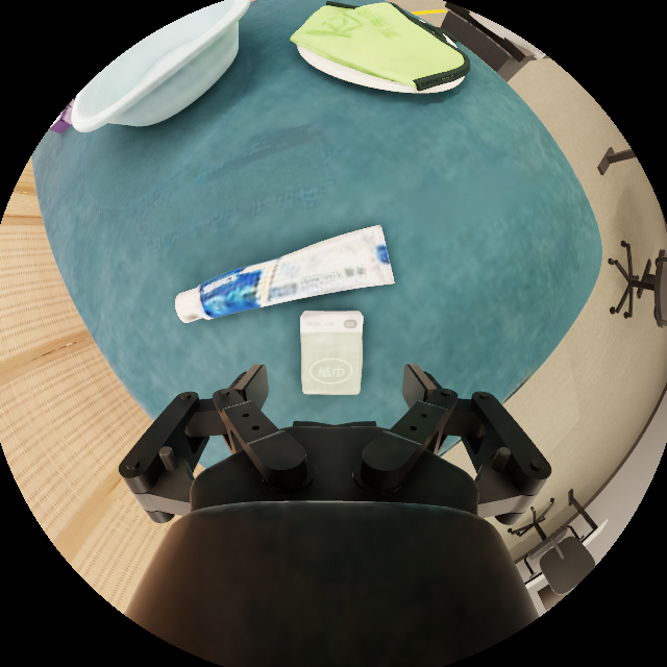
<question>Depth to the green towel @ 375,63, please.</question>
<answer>5.3 inches</answer>
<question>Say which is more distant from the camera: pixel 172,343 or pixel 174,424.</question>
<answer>Pixel 172,343</answer>
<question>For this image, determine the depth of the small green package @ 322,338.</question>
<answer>8.0 inches</answer>
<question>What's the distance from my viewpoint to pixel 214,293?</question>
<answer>7.1 inches</answer>
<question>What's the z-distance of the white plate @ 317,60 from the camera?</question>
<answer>5.3 inches</answer>
